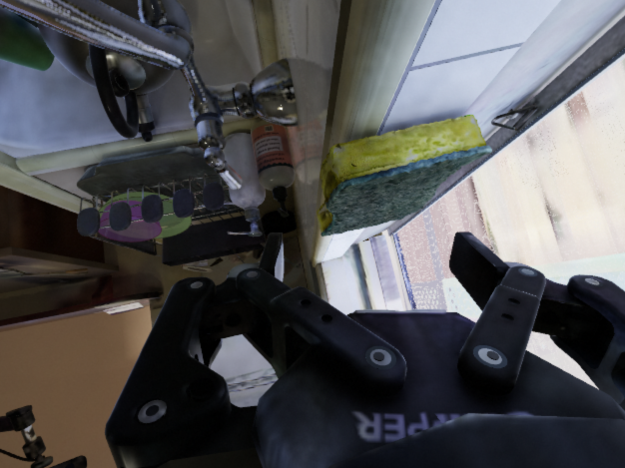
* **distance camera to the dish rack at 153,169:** 64.8 cm
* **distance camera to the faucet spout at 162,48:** 20.1 cm
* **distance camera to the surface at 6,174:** 58.5 cm
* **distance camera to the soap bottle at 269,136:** 57.7 cm
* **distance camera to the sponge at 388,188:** 15.8 cm
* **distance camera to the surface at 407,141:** 14.3 cm
